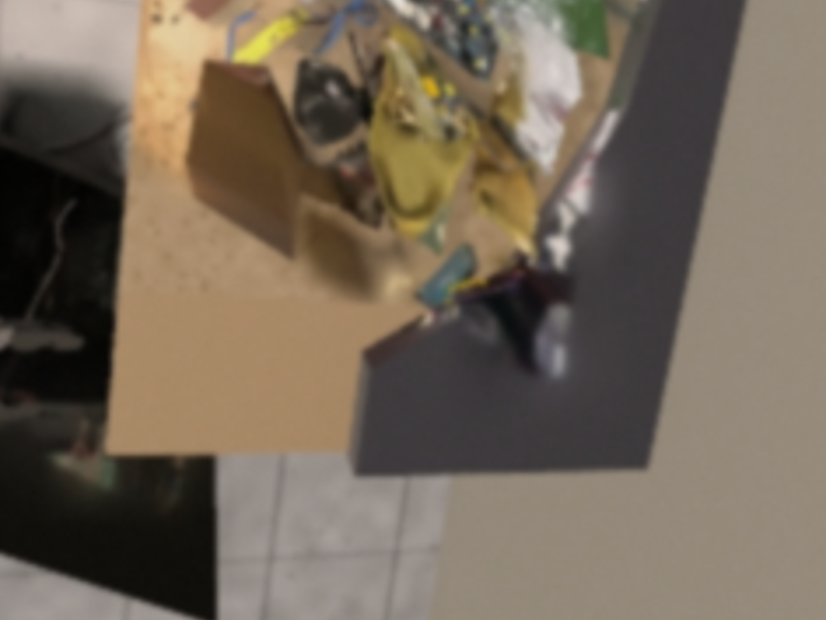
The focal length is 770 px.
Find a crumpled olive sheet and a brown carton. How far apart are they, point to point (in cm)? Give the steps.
Crumpled olive sheet: at (432, 169), depth ≈ 86.6 cm
Brown carton: at (260, 155), depth ≈ 79.7 cm
Difference in the image plane ≈ 17.4 cm
Depth difference = 86.6 − 79.7 = 6.9 cm
Distance = √(difference in the image plane² + depth difference²) = √(17.4² + 6.9²) = 18.7 cm
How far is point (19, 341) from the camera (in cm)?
108.9
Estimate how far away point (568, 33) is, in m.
0.874
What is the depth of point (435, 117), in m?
0.850
